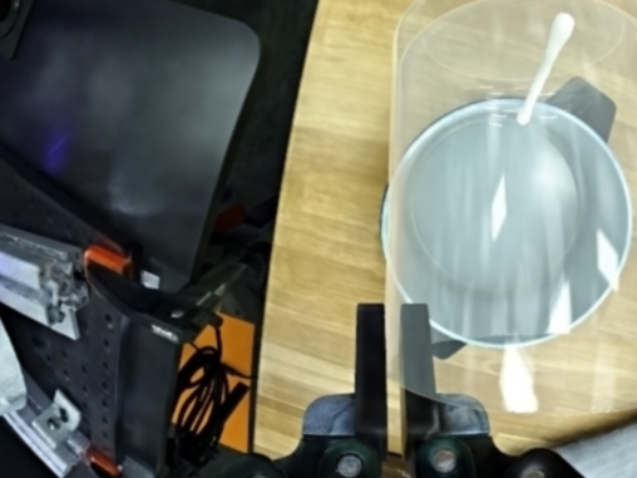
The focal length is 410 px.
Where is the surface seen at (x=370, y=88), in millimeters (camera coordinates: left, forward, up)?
(-29, 232, 90)

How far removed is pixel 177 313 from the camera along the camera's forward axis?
23.1 cm

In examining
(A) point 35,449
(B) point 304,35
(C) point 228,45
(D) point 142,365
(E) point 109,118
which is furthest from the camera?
(B) point 304,35

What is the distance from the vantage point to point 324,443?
0.267 feet

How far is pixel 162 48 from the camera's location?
22.2cm

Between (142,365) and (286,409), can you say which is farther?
(286,409)

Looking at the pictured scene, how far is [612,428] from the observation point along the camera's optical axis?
245 mm

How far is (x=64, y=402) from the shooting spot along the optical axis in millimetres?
333

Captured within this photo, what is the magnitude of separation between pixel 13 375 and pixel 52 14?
0.926 ft

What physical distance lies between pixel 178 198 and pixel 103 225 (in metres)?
0.069

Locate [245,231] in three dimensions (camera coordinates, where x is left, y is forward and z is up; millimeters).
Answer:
(61, 337, 6)

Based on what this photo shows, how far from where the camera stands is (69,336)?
0.295 m

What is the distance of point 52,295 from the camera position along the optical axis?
24.8cm

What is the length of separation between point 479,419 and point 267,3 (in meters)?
1.087

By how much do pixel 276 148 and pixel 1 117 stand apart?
2.590 feet

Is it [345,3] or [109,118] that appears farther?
[109,118]

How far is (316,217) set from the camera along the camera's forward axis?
0.266 m

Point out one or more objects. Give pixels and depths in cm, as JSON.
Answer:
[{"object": "clear container", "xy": [538, 266], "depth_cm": 6.2}]
